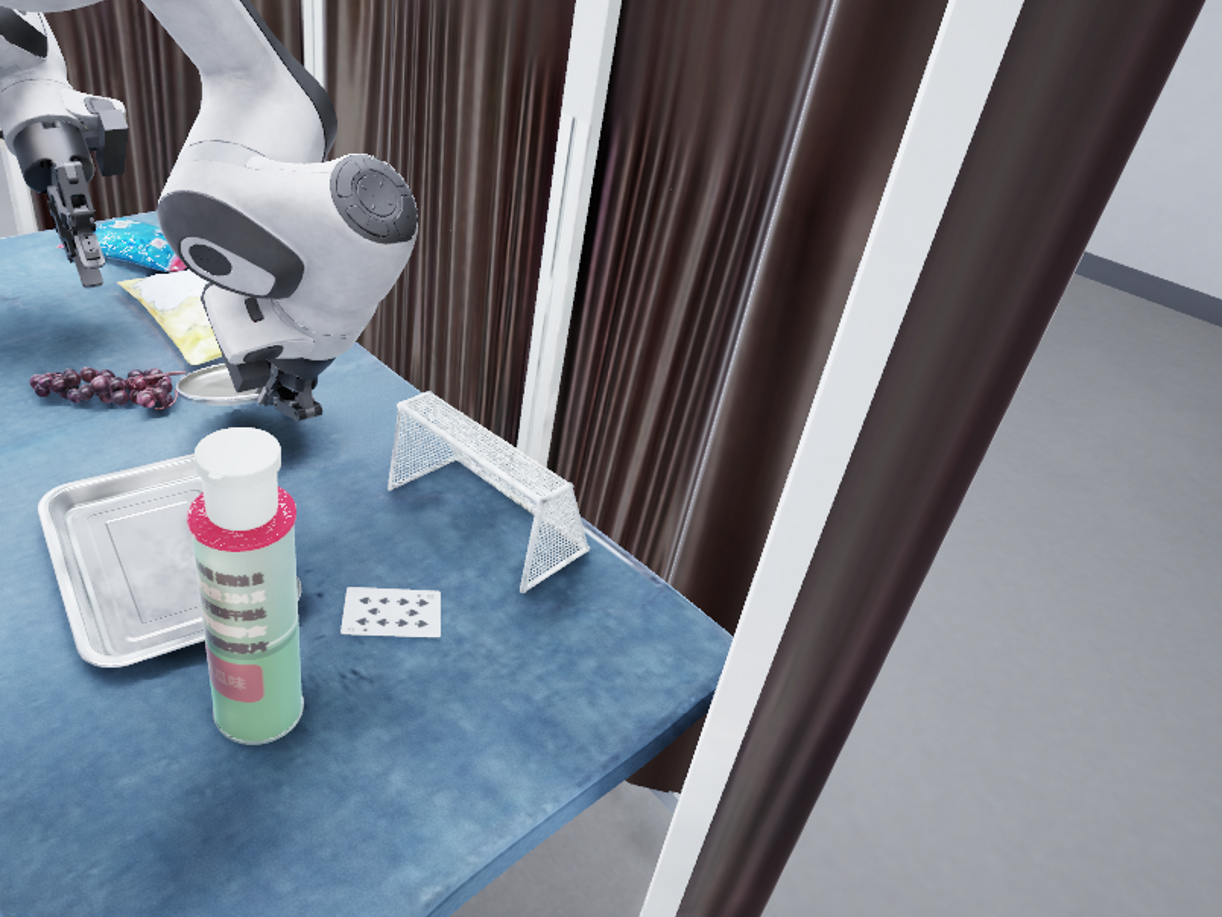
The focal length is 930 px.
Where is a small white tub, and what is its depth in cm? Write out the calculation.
Pixel: (236, 510)
Edge pixels: (205, 506), (277, 500)
Size in pixels = sqrt((277 - 205)^2 + (506 - 500)^2) = 72 px
Physical size ≈ 4.6 cm
Depth = focal length * physical size / size in pixels = 930 * 4.6 / 72 = 59.4 cm
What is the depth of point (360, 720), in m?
0.73
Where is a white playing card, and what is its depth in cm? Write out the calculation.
Pixel: (357, 618)
Edge pixels: (343, 610), (440, 614)
Size in pixels = sqrt((440 - 343)^2 + (614 - 610)^2) = 97 px
Physical size ≈ 8.5 cm
Depth = focal length * physical size / size in pixels = 930 * 8.5 / 97 = 81.5 cm
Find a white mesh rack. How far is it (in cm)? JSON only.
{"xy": [491, 467], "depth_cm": 83.2}
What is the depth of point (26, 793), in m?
0.66
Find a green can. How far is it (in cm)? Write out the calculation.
Pixel: (254, 653)
Edge pixels: (202, 618), (297, 614)
Size in pixels = sqrt((297 - 202)^2 + (618 - 614)^2) = 95 px
Physical size ≈ 6.5 cm
Depth = focal length * physical size / size in pixels = 930 * 6.5 / 95 = 63.6 cm
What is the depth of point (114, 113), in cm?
103.9
